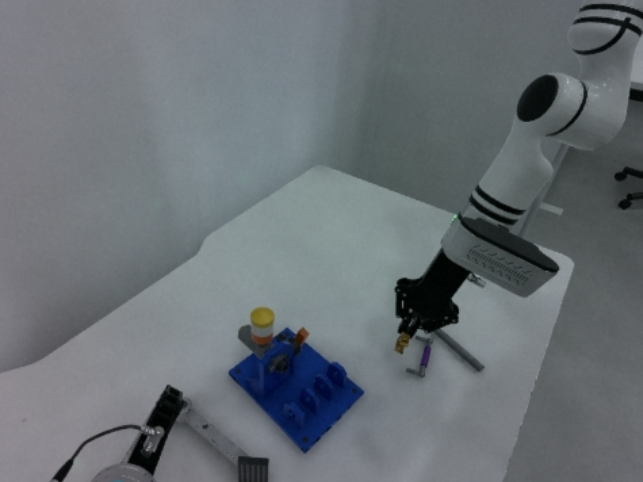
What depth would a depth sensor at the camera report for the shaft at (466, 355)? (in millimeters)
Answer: It's 628 mm away.
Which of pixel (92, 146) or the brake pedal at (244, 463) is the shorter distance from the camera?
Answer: The brake pedal at (244, 463).
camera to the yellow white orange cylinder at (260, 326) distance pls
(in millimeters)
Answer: It's roughly 485 mm from the lens.
